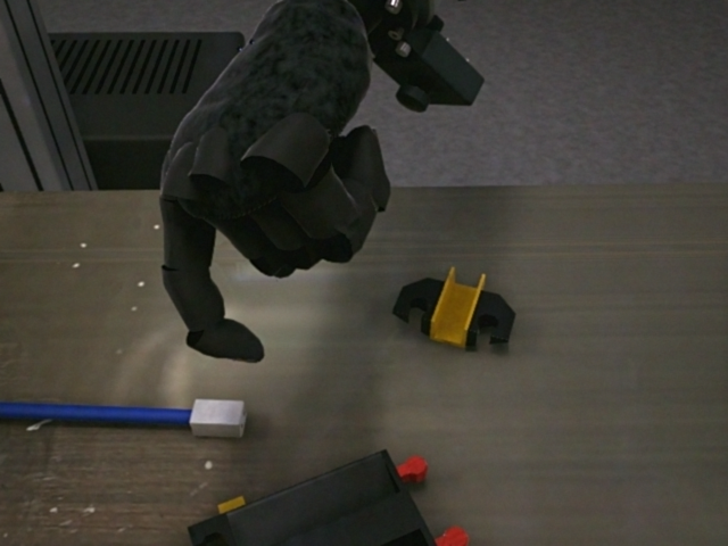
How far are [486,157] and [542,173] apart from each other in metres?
0.15

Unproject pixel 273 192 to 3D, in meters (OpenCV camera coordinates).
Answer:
(-0.034, -0.030, 0.291)

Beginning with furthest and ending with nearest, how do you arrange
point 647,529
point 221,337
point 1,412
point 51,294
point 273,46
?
1. point 51,294
2. point 1,412
3. point 647,529
4. point 221,337
5. point 273,46

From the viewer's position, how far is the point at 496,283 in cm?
62.4

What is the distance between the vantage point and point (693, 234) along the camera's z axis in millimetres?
662

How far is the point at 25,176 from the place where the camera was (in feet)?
2.70

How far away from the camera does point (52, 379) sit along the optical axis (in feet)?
1.84

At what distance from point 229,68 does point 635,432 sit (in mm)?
370

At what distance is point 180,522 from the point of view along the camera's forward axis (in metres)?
0.48

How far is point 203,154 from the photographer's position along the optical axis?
0.29m

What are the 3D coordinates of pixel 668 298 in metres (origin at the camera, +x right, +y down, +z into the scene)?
(0.241, 0.020, 0.610)

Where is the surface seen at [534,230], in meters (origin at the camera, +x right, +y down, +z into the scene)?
(0.148, -0.037, 0.669)

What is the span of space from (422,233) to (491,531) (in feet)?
0.90

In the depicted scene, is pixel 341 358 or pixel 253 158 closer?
pixel 253 158

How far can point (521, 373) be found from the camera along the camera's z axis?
1.836ft

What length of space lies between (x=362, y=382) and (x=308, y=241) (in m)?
0.26

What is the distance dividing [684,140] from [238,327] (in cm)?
192.1

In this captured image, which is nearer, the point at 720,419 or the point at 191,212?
the point at 191,212

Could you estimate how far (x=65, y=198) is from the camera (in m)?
0.71

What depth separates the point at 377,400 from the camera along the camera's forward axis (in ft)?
1.78

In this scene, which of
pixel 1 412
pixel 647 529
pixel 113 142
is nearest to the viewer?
pixel 647 529

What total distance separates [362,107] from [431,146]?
0.842 ft

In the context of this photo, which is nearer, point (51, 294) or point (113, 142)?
point (51, 294)
